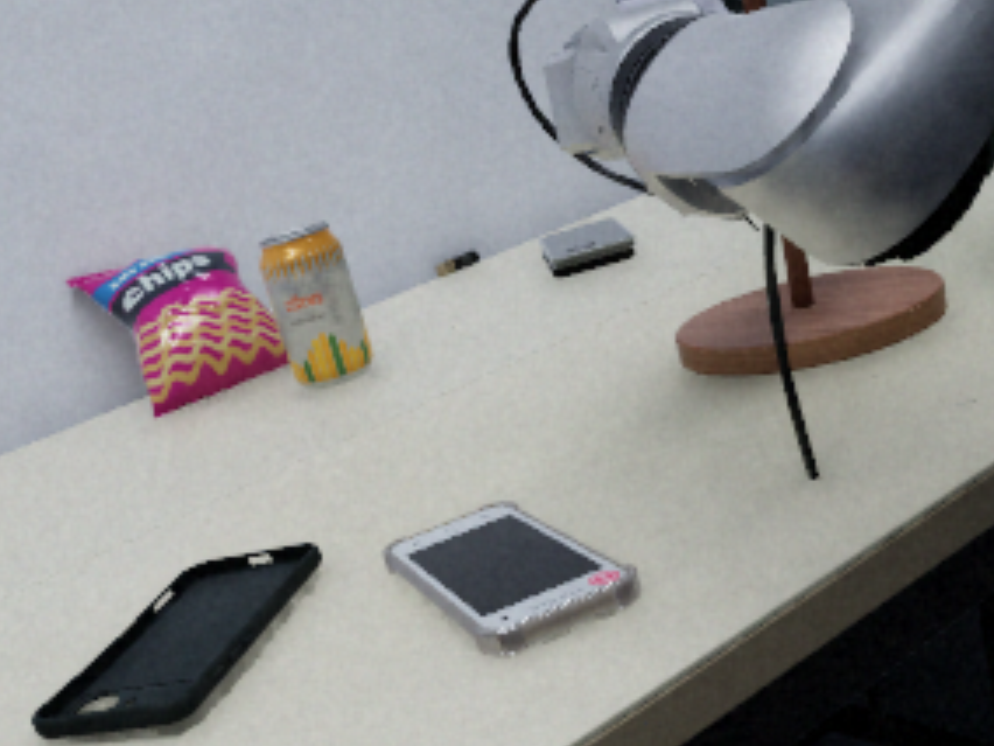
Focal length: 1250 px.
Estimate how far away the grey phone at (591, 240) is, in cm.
111.6
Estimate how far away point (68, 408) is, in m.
1.111
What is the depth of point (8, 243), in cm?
106.8
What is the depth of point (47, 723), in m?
0.480
